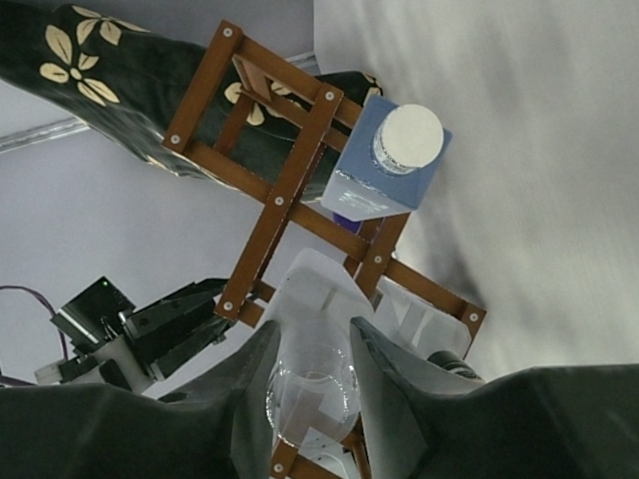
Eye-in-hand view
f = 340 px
the point at (194, 55) z distance from camera ... 18 in
sensor-to-point at (91, 119) distance ... 25 in
camera proximity the clear slim bottle @ (326, 309) vs the brown wooden wine rack @ (377, 261) ... The clear slim bottle
est. distance the clear slim bottle @ (326, 309) to the brown wooden wine rack @ (377, 261) ... 6 in
